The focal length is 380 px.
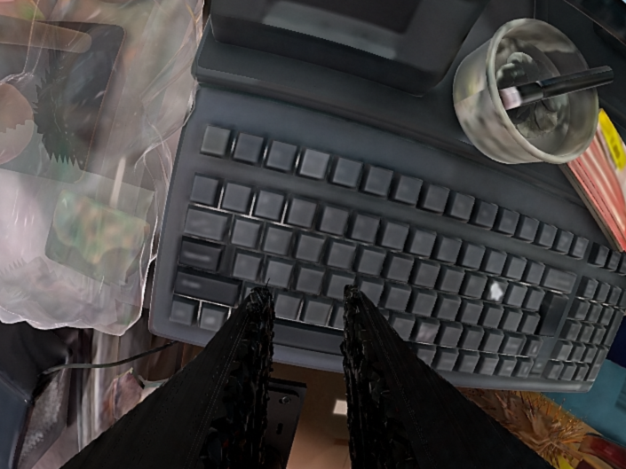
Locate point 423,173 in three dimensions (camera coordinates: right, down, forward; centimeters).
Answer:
(6.7, -3.8, 22.2)

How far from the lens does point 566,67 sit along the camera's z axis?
179 millimetres

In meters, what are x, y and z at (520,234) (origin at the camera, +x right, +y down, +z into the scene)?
(0.140, -0.001, 0.230)

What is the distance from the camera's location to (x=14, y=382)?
210 mm

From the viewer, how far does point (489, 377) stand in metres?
0.259

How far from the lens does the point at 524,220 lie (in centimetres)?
22.8

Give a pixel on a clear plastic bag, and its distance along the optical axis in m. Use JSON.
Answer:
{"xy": [35, 113], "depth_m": 0.145}

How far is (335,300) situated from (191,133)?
13.3 centimetres

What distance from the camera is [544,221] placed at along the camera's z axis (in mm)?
237

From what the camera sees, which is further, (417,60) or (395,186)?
(395,186)

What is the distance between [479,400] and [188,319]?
1.558ft

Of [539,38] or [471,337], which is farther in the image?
[471,337]

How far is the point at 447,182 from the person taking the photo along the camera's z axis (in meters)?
0.225

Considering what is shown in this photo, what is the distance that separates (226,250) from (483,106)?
0.164 metres

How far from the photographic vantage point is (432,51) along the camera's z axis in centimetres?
16.6

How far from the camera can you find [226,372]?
2.22 inches

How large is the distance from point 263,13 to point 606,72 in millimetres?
188

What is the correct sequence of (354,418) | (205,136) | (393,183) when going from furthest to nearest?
1. (393,183)
2. (205,136)
3. (354,418)
